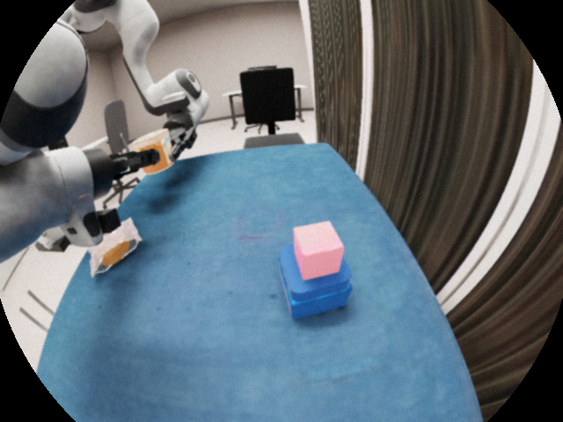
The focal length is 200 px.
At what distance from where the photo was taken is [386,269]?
0.766 feet

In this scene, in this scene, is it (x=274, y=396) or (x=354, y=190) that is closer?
(x=274, y=396)

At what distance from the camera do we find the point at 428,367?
0.404 ft

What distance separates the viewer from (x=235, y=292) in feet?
0.75

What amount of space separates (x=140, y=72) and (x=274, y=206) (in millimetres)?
552

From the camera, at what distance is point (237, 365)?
0.513 feet

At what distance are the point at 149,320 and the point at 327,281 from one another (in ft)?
0.72

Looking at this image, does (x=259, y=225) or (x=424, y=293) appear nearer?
(x=424, y=293)

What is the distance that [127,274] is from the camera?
0.25m

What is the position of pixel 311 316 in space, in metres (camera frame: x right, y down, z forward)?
(0.033, 0.114, 0.197)

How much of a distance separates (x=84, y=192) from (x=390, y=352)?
1.223 ft

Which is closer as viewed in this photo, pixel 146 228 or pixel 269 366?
pixel 269 366

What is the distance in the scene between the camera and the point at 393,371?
0.13 meters

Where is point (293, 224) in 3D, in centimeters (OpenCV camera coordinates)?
(1.9, 2.1, 31.9)

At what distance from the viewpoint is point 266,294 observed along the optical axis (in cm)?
22.4

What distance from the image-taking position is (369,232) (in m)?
0.29

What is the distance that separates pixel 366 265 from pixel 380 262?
0.02 meters
